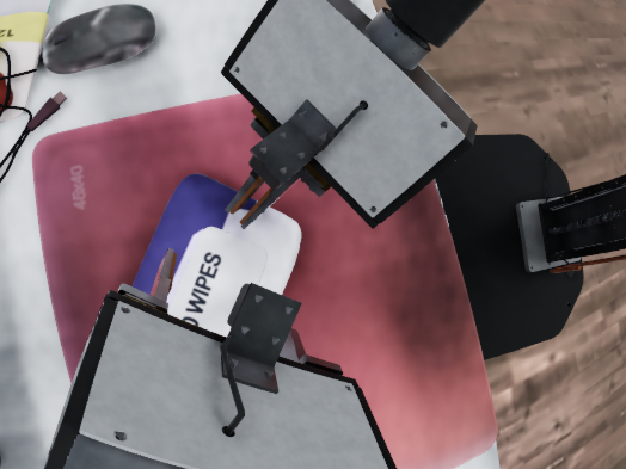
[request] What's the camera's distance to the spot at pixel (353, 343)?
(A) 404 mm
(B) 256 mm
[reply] A
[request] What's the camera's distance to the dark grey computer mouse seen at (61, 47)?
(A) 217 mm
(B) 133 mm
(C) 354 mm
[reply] C
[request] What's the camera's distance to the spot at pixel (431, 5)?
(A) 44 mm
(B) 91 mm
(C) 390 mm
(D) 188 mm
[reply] D
